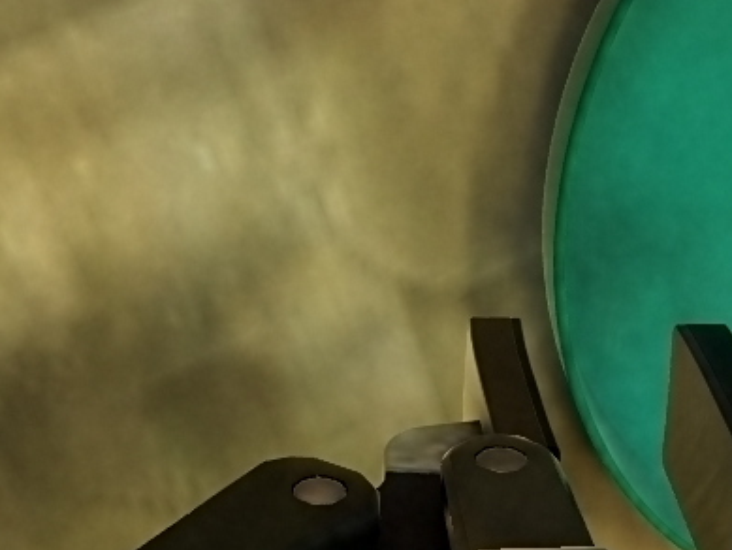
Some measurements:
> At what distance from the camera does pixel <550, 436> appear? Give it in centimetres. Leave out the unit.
13.8
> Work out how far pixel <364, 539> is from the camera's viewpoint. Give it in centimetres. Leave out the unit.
11.9
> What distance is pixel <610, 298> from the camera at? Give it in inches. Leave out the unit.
10.2
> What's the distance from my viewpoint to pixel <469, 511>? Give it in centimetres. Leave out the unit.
11.8
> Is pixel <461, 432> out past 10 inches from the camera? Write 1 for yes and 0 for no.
0
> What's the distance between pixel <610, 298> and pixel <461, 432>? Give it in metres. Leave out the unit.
0.121
